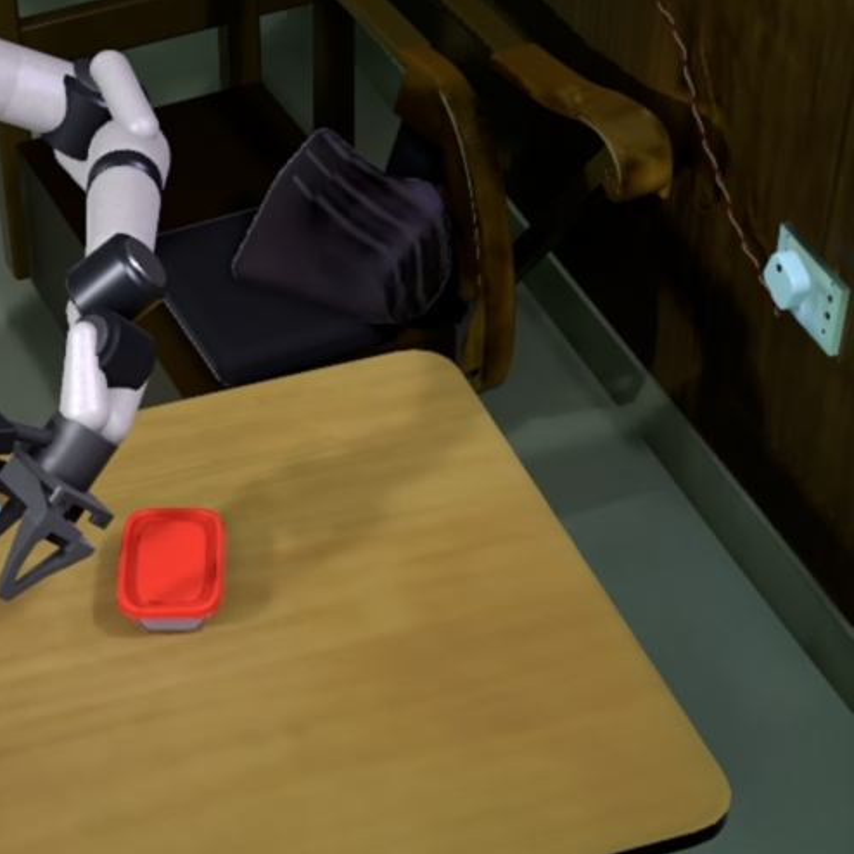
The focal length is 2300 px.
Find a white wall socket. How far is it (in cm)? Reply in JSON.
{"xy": [815, 303], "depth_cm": 227.8}
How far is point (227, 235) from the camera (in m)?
2.656
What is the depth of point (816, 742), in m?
2.375
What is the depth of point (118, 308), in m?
1.787
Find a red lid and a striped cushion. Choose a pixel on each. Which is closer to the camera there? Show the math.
Red lid: at (172, 566), depth ≈ 191.4 cm
Striped cushion: at (298, 286), depth ≈ 253.9 cm
Compare the depths: 191.4 < 253.9
Closer to the camera: red lid
